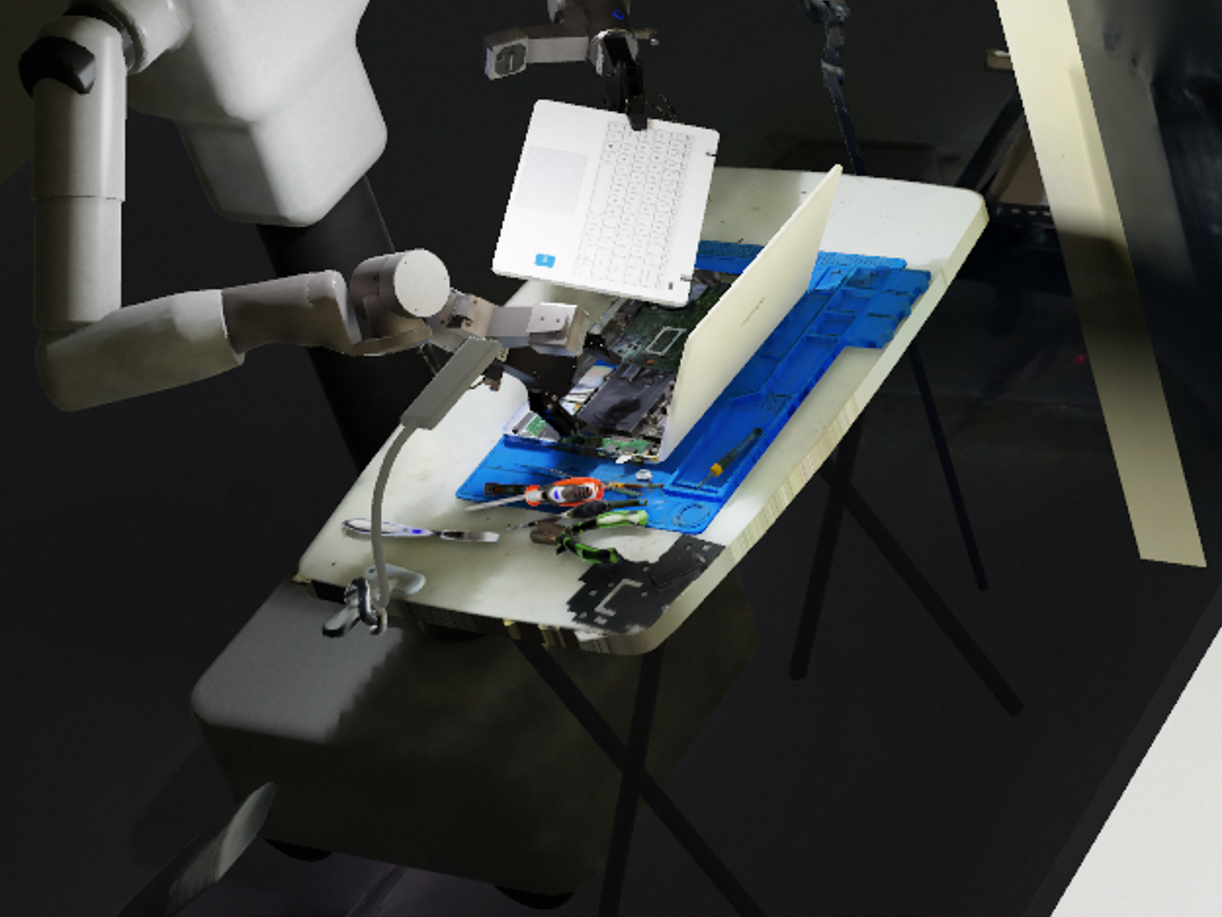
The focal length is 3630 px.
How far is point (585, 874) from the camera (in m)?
4.078
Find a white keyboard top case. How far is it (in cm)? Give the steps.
Position in the image: (595, 171)
Edges: (514, 185), (701, 219)
Apparent size = √((701 - 514)² + (219 - 185)²) = 190 px
True size ≈ 19.8 cm
Distance = focal length × true size / apparent size = 3630 × 19.8 / 190 = 378.3 cm
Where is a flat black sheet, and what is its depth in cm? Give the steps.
Position in the image: (636, 612)
Edges: (567, 611), (703, 570)
Apparent size = √((703 - 567)² + (611 - 570)²) = 142 px
True size ≈ 13.7 cm
Distance = focal length × true size / apparent size = 3630 × 13.7 / 142 = 350.2 cm
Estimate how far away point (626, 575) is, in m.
3.503
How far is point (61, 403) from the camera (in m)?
3.530
